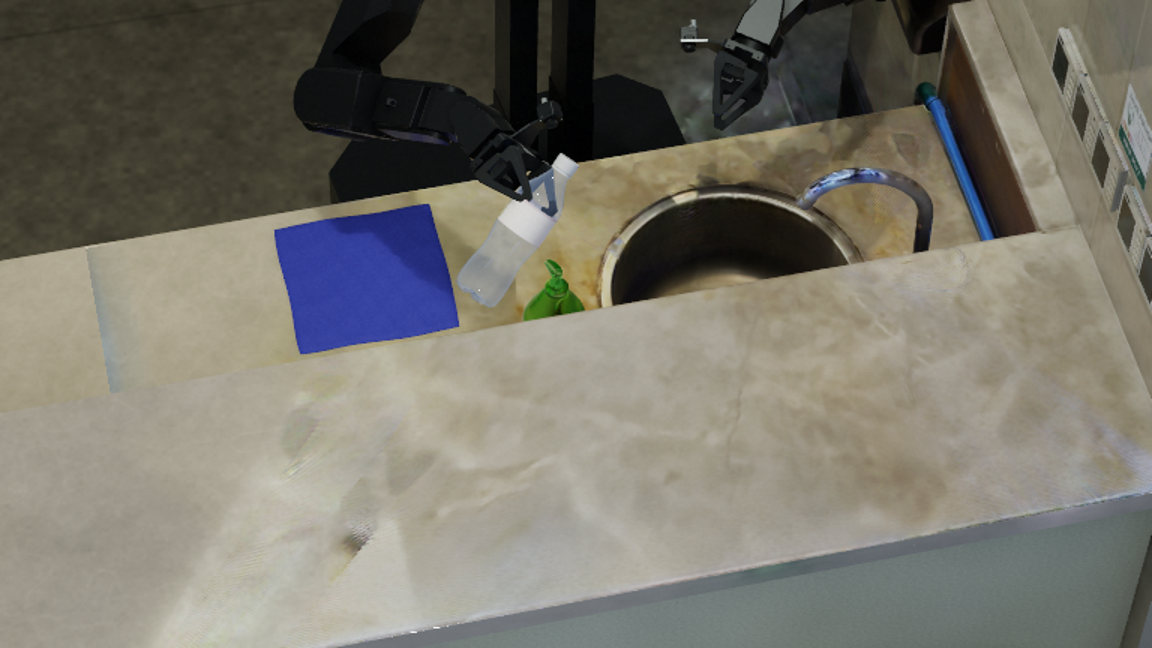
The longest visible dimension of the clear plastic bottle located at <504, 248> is 0.21 metres.
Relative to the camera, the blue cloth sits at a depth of 4.81 metres.
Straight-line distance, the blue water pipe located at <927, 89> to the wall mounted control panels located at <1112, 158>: 0.67 metres.
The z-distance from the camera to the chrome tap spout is 4.54 metres.
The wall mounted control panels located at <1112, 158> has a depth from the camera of 4.39 metres.
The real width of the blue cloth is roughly 0.23 metres.
